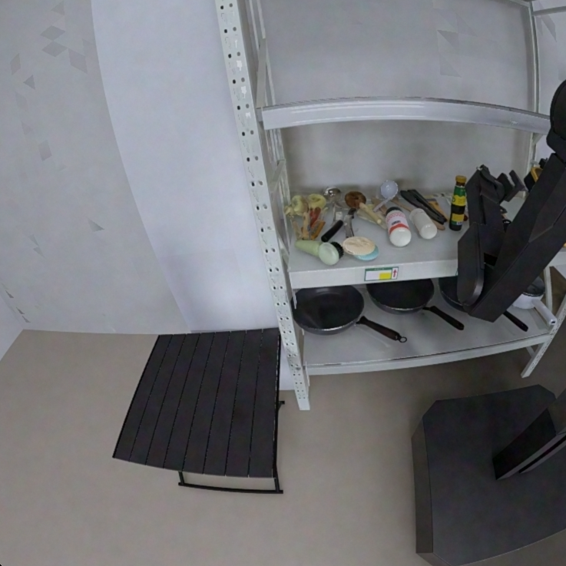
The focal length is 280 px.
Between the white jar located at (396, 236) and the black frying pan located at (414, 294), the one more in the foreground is the white jar.
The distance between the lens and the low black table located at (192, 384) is 0.880 m.
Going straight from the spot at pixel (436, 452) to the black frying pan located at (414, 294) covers 0.710 m.
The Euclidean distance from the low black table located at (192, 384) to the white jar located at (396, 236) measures 0.793 m.
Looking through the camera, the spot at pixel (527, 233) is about 0.306 m away.
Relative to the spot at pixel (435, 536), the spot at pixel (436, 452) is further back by 0.218 m.
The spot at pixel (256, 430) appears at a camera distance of 0.721 m.
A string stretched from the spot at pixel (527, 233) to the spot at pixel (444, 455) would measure 0.758 m.
